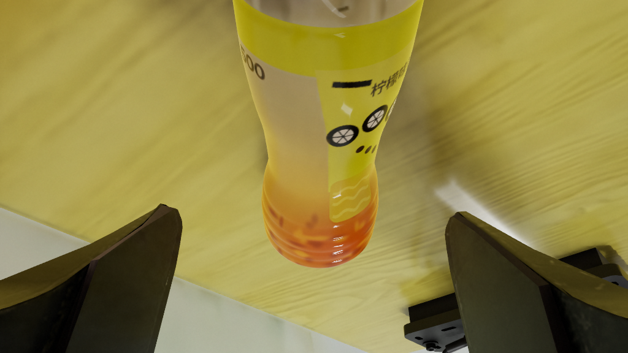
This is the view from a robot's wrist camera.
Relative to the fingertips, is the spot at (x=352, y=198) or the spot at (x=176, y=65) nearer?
the spot at (x=352, y=198)
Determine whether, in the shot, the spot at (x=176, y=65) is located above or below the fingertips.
above
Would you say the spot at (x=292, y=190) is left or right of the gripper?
left
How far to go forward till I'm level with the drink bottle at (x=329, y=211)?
approx. 46 millimeters
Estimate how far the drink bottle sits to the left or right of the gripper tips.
right by 8 millimeters
